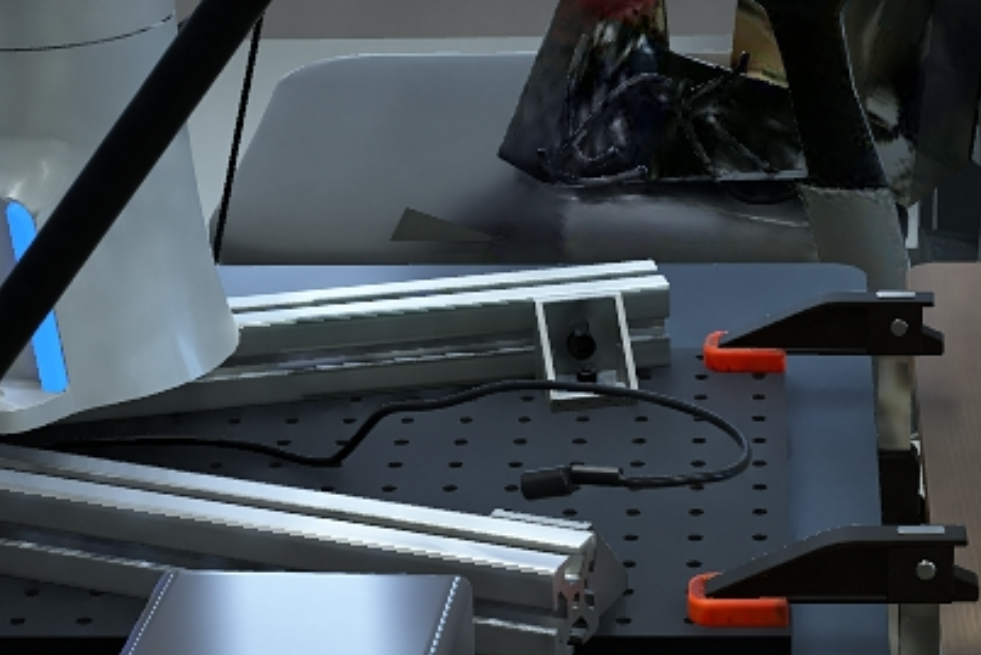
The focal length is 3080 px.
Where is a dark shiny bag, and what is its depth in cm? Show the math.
Pixel: (575, 113)
Opposite edges: (650, 180), (666, 7)
Apparent size = sqrt((666 - 650)**2 + (180 - 7)**2) = 174 px
Physical size ~ 12.3 cm
Depth = focal length * physical size / apparent size = 3080 * 12.3 / 174 = 217.7 cm
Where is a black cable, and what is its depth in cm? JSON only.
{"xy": [602, 473], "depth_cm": 103.0}
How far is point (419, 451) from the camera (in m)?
1.304
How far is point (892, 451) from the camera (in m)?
1.393
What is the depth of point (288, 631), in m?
1.028
